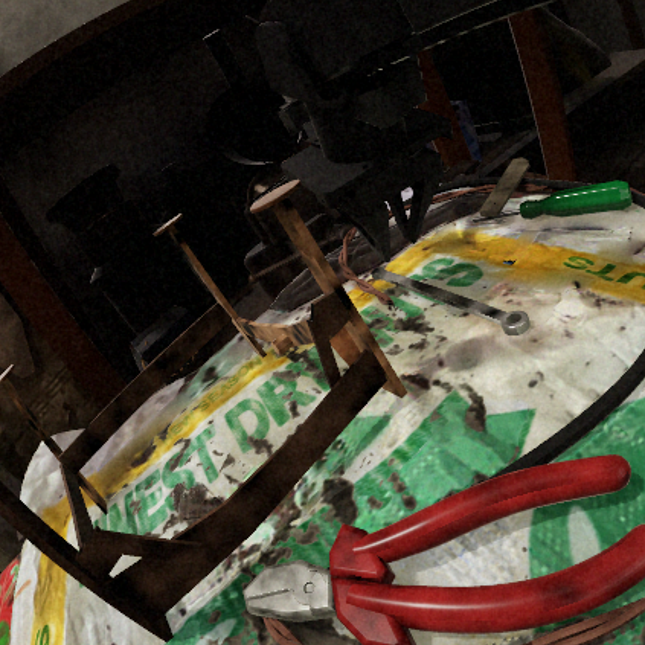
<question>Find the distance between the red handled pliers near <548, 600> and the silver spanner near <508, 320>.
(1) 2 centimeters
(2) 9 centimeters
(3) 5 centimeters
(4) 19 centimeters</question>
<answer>(4) 19 centimeters</answer>
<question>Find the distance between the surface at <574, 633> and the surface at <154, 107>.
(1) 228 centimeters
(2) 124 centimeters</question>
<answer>(2) 124 centimeters</answer>
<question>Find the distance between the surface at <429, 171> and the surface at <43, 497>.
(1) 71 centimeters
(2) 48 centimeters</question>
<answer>(2) 48 centimeters</answer>
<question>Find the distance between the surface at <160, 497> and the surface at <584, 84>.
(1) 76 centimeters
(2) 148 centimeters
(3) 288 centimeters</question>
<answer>(2) 148 centimeters</answer>
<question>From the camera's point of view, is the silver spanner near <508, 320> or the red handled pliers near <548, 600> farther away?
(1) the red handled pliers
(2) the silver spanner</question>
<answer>(2) the silver spanner</answer>
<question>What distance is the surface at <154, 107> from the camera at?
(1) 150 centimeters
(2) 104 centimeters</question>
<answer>(2) 104 centimeters</answer>
